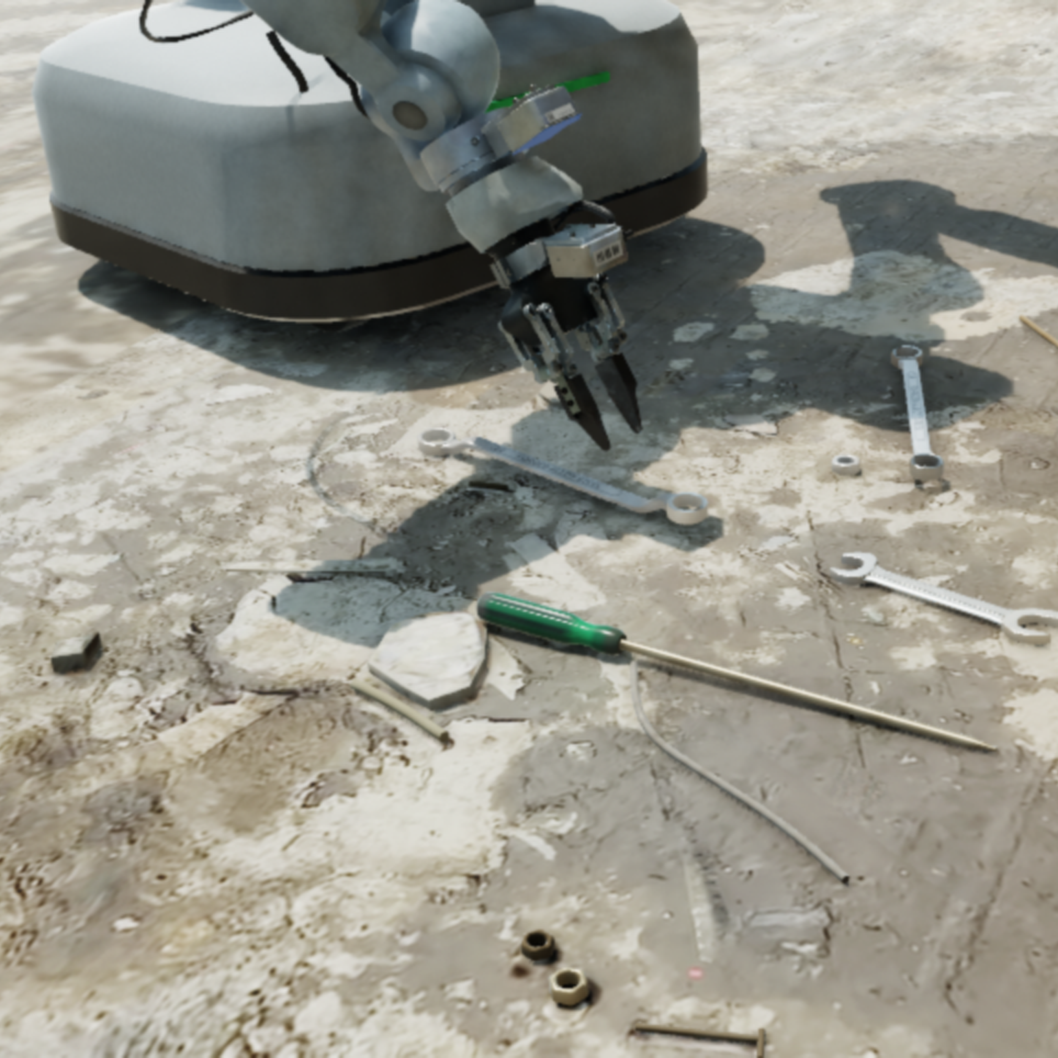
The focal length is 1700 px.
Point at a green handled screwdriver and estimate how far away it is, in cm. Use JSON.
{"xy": [506, 618], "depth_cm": 112.8}
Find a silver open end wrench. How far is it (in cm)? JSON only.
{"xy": [976, 608], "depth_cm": 111.3}
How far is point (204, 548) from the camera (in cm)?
128.1
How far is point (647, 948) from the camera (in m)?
0.851
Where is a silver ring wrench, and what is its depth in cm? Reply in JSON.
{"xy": [632, 502], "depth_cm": 128.6}
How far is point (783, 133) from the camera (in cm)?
226.4
